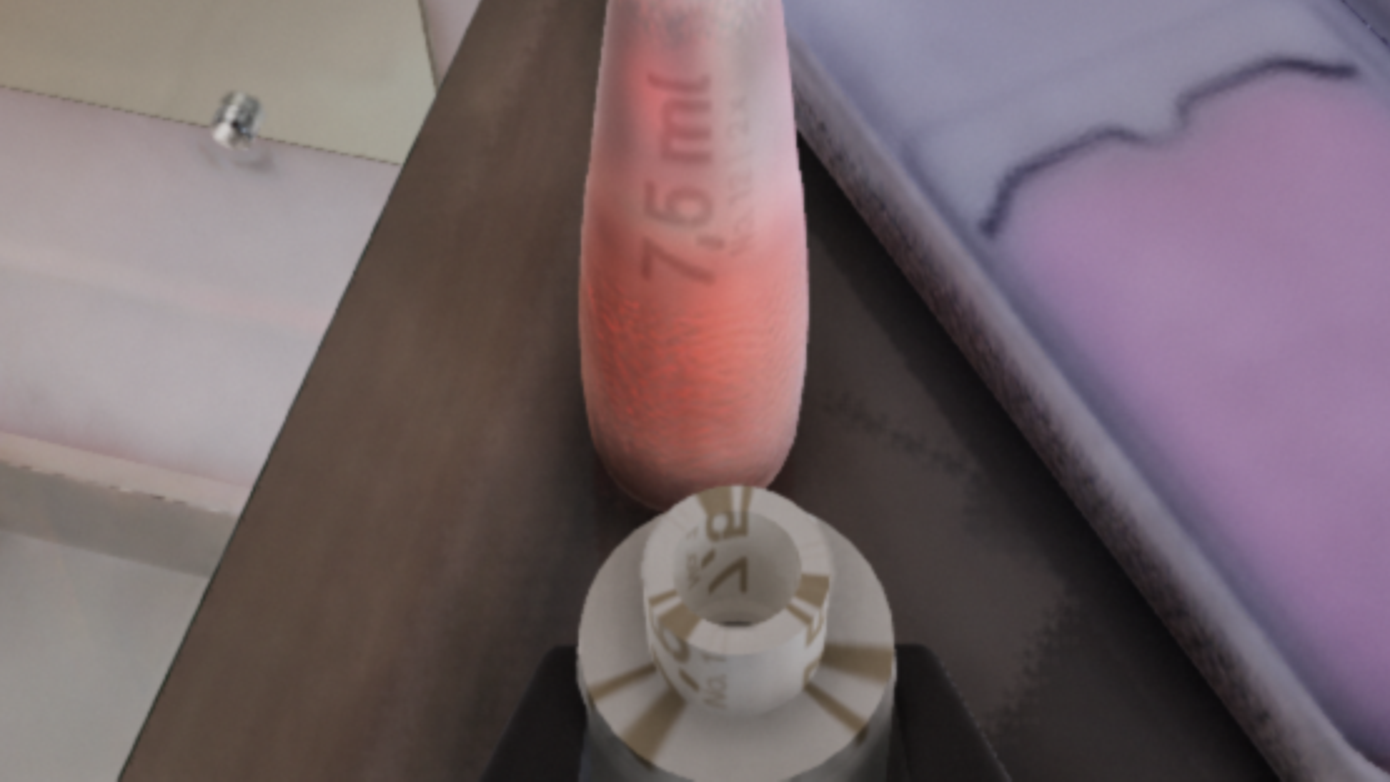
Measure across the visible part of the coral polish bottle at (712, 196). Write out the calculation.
Physical size: about 1.9 cm
Endpoints: (584, 196), (803, 196)
Apparent size = 803 - 584 = 219 px
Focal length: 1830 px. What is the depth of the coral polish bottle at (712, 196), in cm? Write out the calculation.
Distance = focal length * physical size / apparent size = 1830 * 1.9 / 219 = 15.9 cm
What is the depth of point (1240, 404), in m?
0.197
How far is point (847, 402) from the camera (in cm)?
20.0
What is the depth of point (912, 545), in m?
0.190
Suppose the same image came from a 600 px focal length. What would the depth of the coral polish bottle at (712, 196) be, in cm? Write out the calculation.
Distance = focal length * physical size / apparent size = 600 * 1.9 / 219 = 5.2 cm
